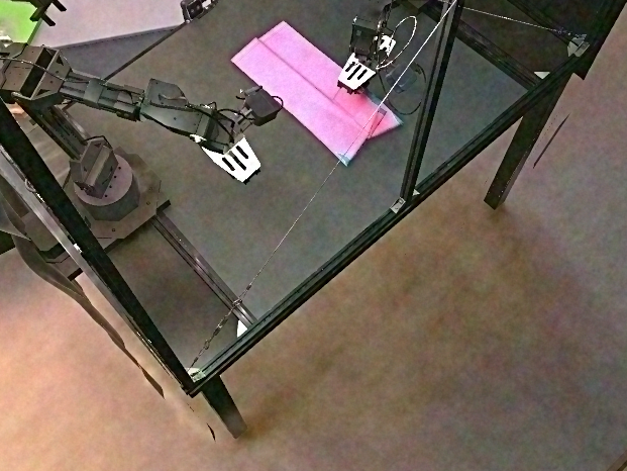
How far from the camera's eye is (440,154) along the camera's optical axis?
1.575m

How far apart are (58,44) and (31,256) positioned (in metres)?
1.033

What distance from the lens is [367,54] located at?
1.387m

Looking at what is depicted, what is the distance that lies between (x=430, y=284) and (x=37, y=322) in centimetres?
127.5

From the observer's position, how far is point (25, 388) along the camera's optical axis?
2.114m

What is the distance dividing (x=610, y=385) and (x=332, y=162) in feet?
3.828

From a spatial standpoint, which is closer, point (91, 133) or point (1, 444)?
point (91, 133)

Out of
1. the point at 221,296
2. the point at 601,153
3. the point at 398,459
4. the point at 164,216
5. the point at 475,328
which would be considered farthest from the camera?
the point at 601,153

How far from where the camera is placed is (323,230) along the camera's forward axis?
58.98 inches

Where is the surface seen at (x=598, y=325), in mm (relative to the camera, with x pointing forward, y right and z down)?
(2200, 865, 276)

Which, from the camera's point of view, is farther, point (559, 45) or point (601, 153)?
point (601, 153)

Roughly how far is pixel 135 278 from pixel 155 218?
0.455 feet

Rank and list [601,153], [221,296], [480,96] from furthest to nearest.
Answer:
[601,153], [480,96], [221,296]

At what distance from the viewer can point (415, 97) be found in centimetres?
163.8

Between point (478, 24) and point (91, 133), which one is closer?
point (91, 133)

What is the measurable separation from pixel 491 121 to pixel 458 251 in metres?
0.763

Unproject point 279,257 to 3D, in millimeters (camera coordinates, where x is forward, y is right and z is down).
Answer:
(1473, -73, 46)

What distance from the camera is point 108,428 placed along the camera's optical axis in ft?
6.775

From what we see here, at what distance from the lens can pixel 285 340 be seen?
2.180 m

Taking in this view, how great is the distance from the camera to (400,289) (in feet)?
7.380

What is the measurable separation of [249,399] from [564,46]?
50.71 inches

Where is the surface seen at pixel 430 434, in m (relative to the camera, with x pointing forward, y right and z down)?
(2.063, 0.340, 0.580)

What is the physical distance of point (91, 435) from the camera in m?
2.056
